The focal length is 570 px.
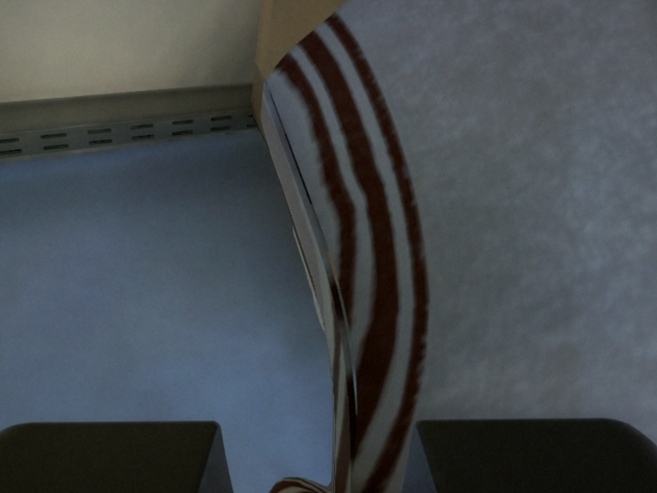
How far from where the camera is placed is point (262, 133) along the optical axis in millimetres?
464

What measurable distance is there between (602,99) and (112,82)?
406 millimetres

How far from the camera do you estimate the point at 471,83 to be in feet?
0.409

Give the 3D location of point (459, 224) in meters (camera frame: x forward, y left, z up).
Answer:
(0.114, -0.026, 0.004)

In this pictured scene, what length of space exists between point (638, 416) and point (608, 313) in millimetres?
17

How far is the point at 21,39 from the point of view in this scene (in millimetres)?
387

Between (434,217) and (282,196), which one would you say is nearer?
(434,217)

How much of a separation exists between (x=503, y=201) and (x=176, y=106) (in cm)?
38.9

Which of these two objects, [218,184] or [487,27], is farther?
[218,184]

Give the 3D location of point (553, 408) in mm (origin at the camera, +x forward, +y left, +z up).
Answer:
(98, -39, -28)

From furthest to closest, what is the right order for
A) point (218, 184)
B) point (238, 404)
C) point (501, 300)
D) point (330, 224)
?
point (218, 184) > point (238, 404) > point (330, 224) > point (501, 300)

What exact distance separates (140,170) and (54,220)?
0.083 metres

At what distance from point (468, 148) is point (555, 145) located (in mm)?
17

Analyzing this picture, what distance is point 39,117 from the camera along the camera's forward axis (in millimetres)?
415

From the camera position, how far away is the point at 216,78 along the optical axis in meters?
0.477

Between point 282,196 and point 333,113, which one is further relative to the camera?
point 282,196

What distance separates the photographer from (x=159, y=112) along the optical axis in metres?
0.446

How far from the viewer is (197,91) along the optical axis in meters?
0.471

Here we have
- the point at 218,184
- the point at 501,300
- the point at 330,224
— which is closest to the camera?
the point at 501,300

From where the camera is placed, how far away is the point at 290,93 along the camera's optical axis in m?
0.145

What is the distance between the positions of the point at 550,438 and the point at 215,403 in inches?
13.39

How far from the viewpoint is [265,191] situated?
1.616ft

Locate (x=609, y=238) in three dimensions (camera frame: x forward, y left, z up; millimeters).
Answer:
(104, -51, 1)
